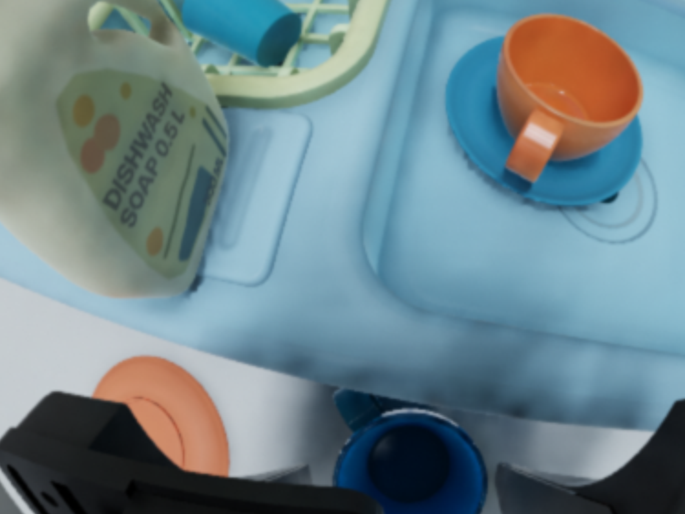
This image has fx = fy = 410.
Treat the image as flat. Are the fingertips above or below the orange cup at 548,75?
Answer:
below
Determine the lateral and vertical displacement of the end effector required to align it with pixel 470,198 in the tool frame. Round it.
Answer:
right: 3 cm and up: 9 cm
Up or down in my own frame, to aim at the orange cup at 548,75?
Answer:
up
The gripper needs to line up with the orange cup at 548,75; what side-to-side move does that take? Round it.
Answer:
right: 7 cm
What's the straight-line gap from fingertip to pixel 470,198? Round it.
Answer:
12 cm
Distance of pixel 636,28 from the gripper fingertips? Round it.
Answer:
24 cm
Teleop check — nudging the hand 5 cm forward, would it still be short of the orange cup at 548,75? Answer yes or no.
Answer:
yes
